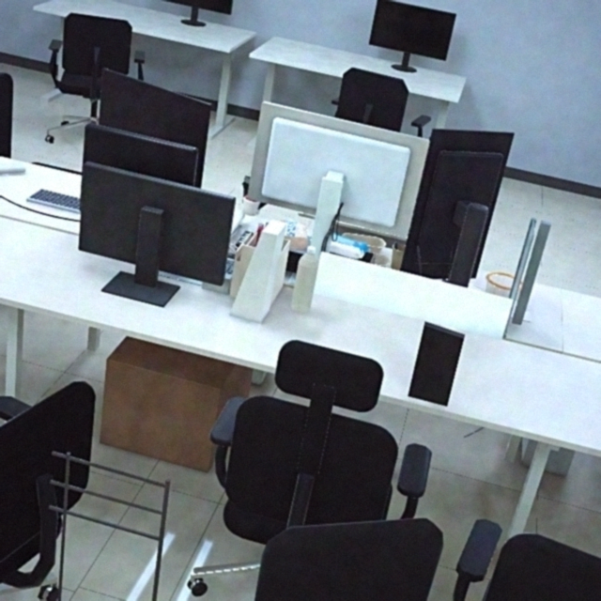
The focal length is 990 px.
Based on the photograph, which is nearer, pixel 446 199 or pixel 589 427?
pixel 589 427

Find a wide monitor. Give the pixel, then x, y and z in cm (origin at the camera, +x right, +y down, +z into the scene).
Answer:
(339, 153), at (14.5, -54.8, 368.5)

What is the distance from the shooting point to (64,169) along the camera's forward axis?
5.251 meters

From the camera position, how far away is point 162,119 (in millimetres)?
3777

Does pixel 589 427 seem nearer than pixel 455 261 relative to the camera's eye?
Yes

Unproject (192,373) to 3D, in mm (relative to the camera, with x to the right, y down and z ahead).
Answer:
(-412, 279, 3788)

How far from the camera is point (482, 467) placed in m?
4.248

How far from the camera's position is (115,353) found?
3825 millimetres

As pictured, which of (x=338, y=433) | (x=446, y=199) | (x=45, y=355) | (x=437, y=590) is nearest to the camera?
(x=338, y=433)

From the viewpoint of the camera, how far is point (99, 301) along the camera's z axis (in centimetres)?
344.0

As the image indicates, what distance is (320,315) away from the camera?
3618mm

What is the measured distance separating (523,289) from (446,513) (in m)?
0.939

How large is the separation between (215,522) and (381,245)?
1374 millimetres

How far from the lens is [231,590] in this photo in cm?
335.0

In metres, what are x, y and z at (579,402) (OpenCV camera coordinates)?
(0.950, 0.346, 3.360)

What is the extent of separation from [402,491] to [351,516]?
201 mm

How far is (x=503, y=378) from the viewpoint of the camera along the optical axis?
342.0 centimetres

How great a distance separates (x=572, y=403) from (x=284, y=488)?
113.7cm
